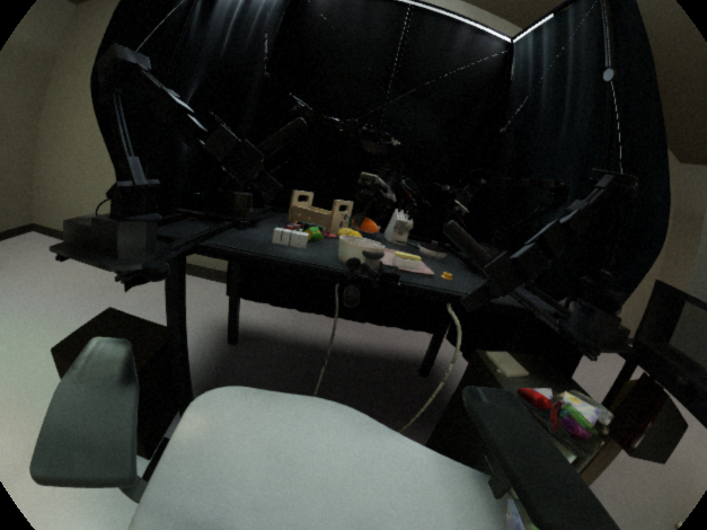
> Compute the depth of the point at column 594, row 272 in camera coordinates. Report lengths in cm. Use a full sentence.
From the lens, the point at column 594, row 272 is about 63.1 cm away.
> For this image, is the white toy knife block at column 398, row 235 less than 270 cm away from the camera?
Yes
> Which of these two is further from the camera: the point at column 540, row 288, the point at column 179, row 250? Use a full sentence.
Out of the point at column 540, row 288 and the point at column 179, row 250, the one further from the camera is the point at column 540, row 288.
> From the camera's point of view, which is nearer: the point at column 330, row 26 or the point at column 173, row 190? Use a full sentence.
Between the point at column 173, row 190 and the point at column 330, row 26, the nearer to the camera turns out to be the point at column 173, row 190.
> How far from the camera would you say the point at column 299, row 34 is, in cm? Use a full sentence.
From the lens, the point at column 299, row 34 is about 107.8 cm away.
> From where this photo was taken, how far away is the point at column 382, row 289, in cm? Use a full sentence.
The distance from the camera to the point at column 382, row 289 comes out to 64.7 cm.
> What distance separates the point at column 540, row 288 from the white toy knife block at column 398, row 235, in cm? Use a full sentence.
From the point at column 540, row 288 to the white toy knife block at column 398, row 235 it is 60.6 cm.
